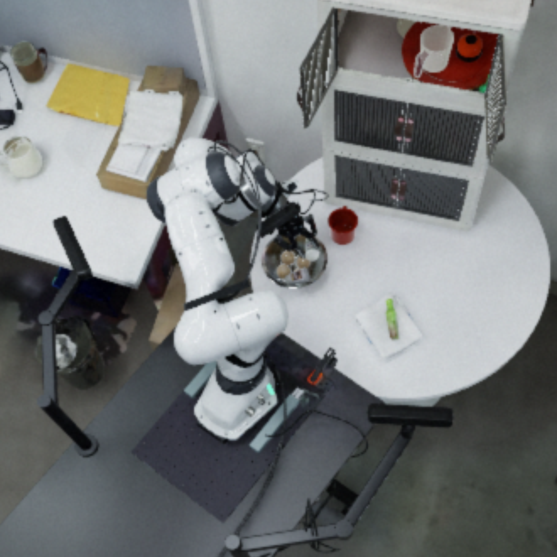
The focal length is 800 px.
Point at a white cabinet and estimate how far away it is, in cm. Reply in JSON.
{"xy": [350, 31], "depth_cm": 210.8}
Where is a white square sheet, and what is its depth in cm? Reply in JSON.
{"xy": [385, 348], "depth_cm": 234.1}
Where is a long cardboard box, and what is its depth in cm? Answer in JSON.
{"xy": [118, 173], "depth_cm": 254.8}
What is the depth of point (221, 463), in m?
2.03
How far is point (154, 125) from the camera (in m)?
2.59
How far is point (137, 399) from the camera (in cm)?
212.0
